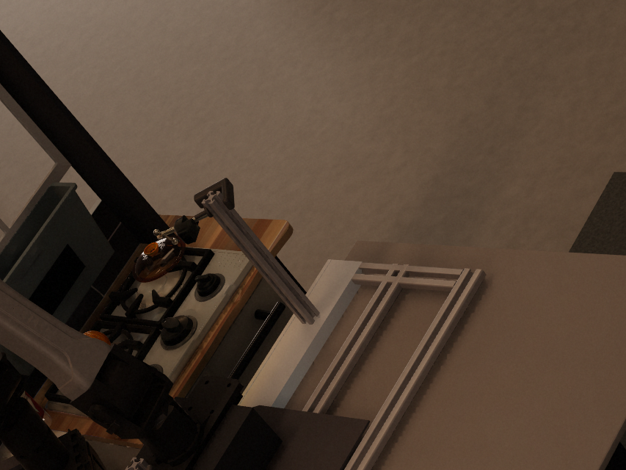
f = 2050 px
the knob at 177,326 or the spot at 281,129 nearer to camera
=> The knob at 177,326.
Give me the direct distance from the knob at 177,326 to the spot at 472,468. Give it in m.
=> 0.59 m.
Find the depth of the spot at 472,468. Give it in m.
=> 2.27 m.
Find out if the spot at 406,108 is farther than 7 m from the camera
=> No.
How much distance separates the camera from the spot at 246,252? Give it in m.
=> 2.51 m.
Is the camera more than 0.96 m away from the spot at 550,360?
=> Yes.
